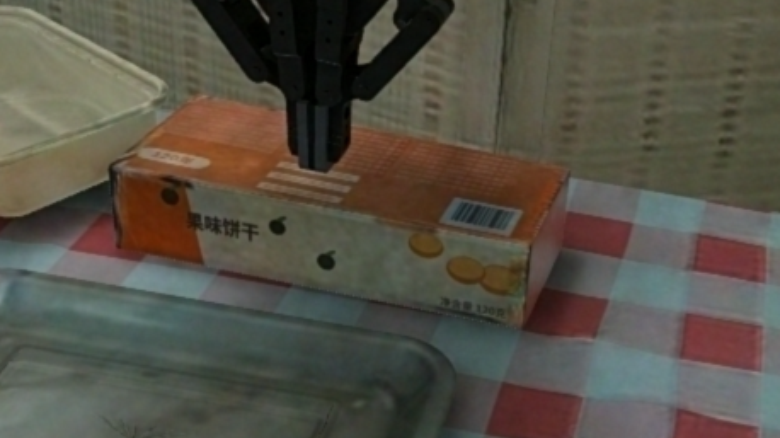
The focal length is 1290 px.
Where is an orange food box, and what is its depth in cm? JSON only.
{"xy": [160, 186], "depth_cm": 65.7}
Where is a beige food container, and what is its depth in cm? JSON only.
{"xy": [40, 111], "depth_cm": 80.8}
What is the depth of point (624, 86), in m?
0.915
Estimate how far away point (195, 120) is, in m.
0.710
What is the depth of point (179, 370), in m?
0.598
